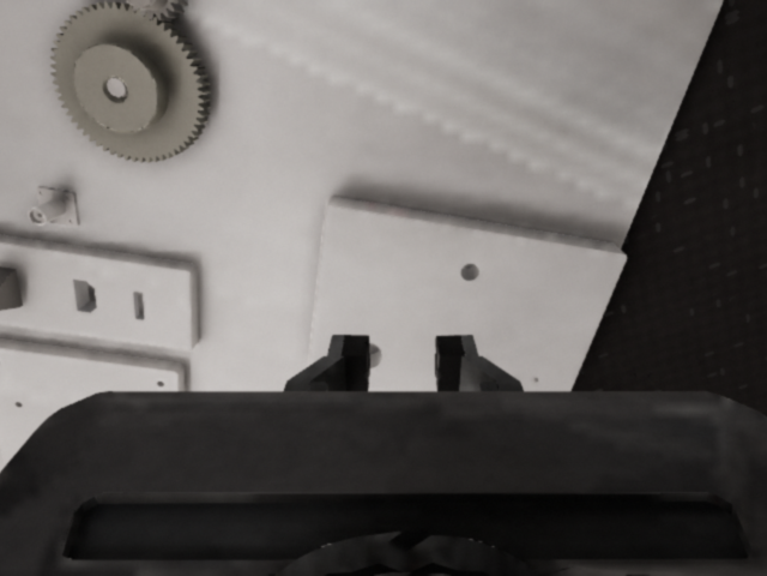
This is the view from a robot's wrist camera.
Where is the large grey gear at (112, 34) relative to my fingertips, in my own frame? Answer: 11.8cm left, 11.5cm up and 5.5cm forward to get there.
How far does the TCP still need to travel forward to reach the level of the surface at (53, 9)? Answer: Estimated 6.5cm.
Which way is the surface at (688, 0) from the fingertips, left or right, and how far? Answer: About 11.9cm right, I think.
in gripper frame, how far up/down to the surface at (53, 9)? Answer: The up/down move of the end effector in its own frame that lines it up with the surface at (53, 9) is 12.4cm up.
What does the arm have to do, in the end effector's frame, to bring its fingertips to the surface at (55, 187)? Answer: In the end effector's own frame, reaching the surface at (55, 187) takes a move of 16.8cm left, 4.9cm up and 6.5cm forward.
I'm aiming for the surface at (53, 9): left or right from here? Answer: Should be left.
